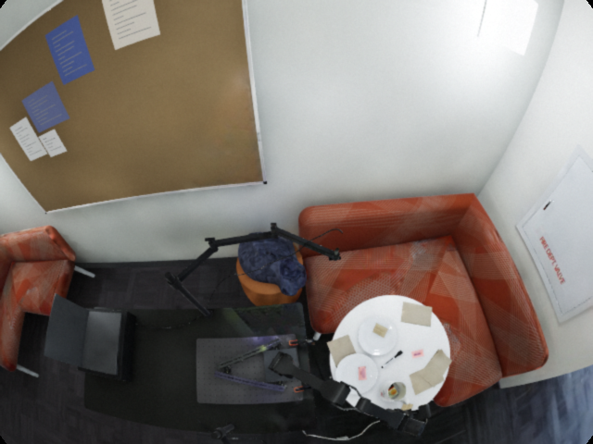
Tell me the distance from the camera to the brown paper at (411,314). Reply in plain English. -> From where the picture was taken, the brown paper at (411,314) is about 108.9 cm away.
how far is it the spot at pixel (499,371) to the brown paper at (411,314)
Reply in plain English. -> Measured in 3D, the distance from the spot at pixel (499,371) to the brown paper at (411,314) is 91.7 cm.
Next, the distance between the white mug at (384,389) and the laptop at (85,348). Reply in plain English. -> Straight-line distance, the white mug at (384,389) to the laptop at (85,348): 140.1 cm.
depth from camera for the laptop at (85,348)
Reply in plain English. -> In this image, the depth of the laptop at (85,348) is roughly 82.1 cm.
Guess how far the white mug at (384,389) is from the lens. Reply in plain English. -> The z-distance from the camera to the white mug at (384,389) is 82.2 cm.
